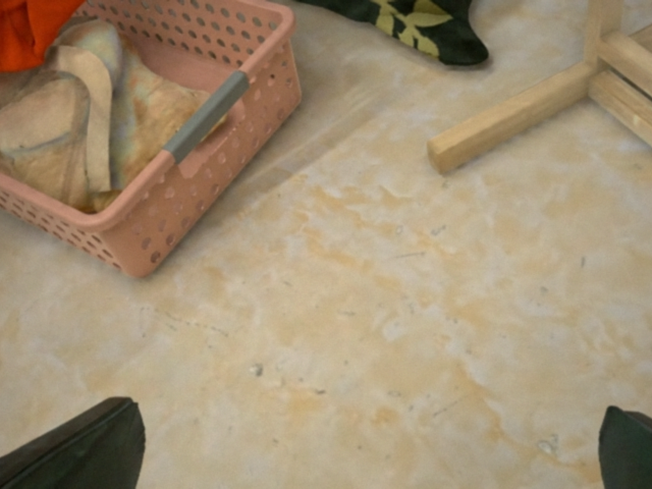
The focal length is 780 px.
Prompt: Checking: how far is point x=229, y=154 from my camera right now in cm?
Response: Around 54.5 cm.

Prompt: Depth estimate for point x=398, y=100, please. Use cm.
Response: Around 58.2 cm.

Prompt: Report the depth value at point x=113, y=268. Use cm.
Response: Around 53.7 cm.

